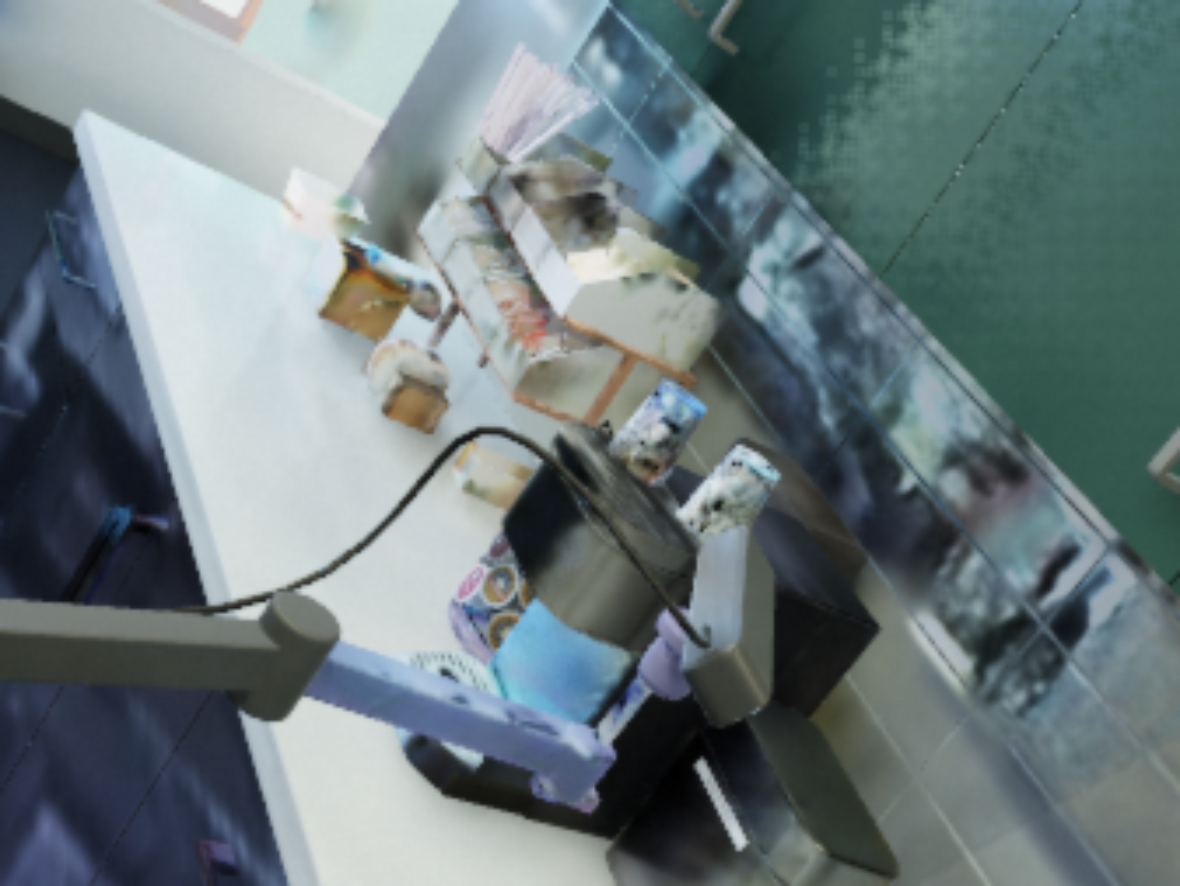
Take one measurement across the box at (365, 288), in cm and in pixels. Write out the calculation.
Physical span ≈ 18.9 cm
Edges: (312, 265), (437, 321)
Span in the image = sqrt((437 - 312)^2 + (321 - 265)^2) = 137 px
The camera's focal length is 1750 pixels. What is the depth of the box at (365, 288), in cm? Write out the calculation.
Distance from the camera = focal length * physical span / span in the image = 1750 * 18.9 / 137 = 241.4 cm
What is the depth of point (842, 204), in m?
1.574
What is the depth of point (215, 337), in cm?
214.0
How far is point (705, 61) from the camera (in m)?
1.808
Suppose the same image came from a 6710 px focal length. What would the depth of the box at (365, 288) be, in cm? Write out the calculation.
Distance from the camera = focal length * physical span / span in the image = 6710 * 18.9 / 137 = 925.7 cm
